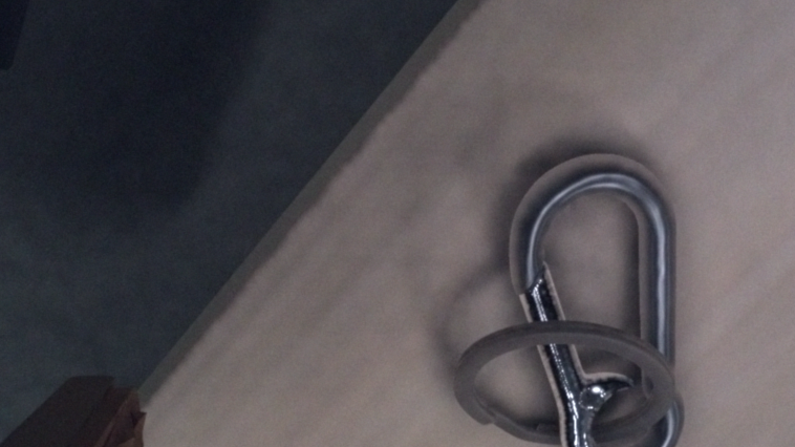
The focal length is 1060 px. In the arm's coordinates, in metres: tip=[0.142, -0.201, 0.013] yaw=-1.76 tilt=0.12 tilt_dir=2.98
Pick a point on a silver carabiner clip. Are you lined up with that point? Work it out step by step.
Silver carabiner clip: at (656, 282)
Going straight down, the gripper lands at: (499, 237)
Error right in the picture ≈ 0.021 m
Error up in the picture ≈ -0.004 m
Picture right, in the arm's axes = (cos(yaw), sin(yaw)) = (cos(-1.76), sin(-1.76)) = (-0.188, -0.982)
Picture up, in the arm's axes = (-sin(yaw), cos(yaw)) = (0.982, -0.188)
Move = error right × picture right + error up × picture up = 0.021 × (-0.188, -0.982) + (-0.004) × (0.982, -0.188) = (-0.008, -0.020) m
Target = tip + move = (0.142, -0.201) + (-0.008, -0.020) = (0.134, -0.221) m
Distance to move = √((-0.008)² + (-0.020)²) = 0.022 m
Lined up (within 0.02 m)? 0.022 ≥ 0.02, so no
